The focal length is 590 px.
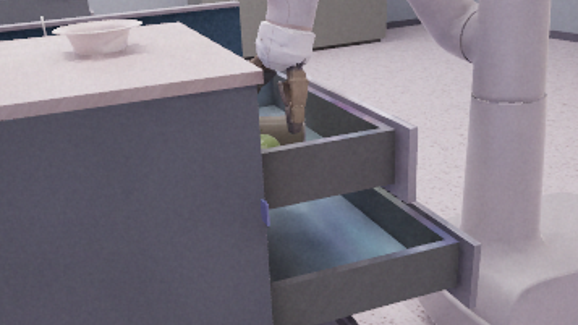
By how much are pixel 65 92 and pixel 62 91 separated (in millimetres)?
13

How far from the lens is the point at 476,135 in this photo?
1.343m

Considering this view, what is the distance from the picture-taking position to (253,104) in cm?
80.9

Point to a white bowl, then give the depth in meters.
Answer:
(101, 36), 0.959 meters

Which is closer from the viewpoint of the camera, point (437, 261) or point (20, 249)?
point (20, 249)

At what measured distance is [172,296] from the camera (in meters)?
0.860

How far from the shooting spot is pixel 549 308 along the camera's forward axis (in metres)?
1.352

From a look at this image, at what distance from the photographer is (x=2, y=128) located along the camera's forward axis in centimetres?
69.5

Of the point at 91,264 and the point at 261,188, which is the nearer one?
the point at 91,264

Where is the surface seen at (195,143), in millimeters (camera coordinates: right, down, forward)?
(-129, -27, 795)

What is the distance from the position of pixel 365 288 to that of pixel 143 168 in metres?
0.472

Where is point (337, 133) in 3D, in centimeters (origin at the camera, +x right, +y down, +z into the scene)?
(9.1, -5.6, 112.5)

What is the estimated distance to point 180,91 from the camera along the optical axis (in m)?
0.761

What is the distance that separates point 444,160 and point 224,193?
211.0 centimetres

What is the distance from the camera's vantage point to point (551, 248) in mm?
1434

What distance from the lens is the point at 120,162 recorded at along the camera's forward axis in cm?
76.5

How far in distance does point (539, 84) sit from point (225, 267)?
802mm

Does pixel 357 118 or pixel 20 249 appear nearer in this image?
pixel 20 249
